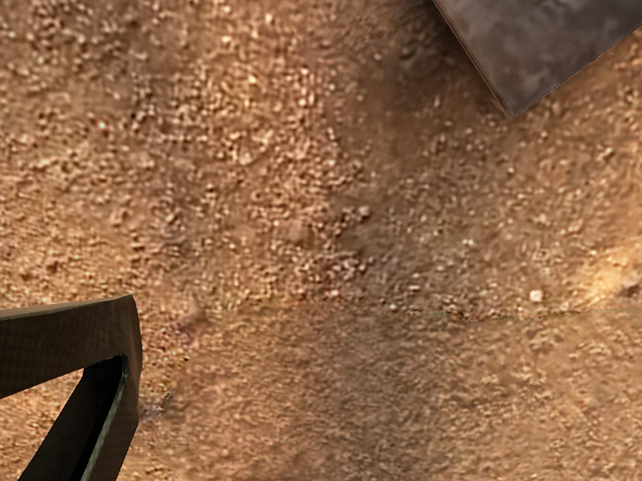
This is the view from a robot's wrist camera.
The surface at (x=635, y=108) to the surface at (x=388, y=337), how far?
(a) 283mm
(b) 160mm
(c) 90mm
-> b
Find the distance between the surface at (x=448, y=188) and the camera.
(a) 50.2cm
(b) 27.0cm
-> b
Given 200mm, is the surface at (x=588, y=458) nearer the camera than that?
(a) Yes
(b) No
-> b
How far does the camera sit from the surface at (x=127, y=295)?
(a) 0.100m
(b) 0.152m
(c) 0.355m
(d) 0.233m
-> a
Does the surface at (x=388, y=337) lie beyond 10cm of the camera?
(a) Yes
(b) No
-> a
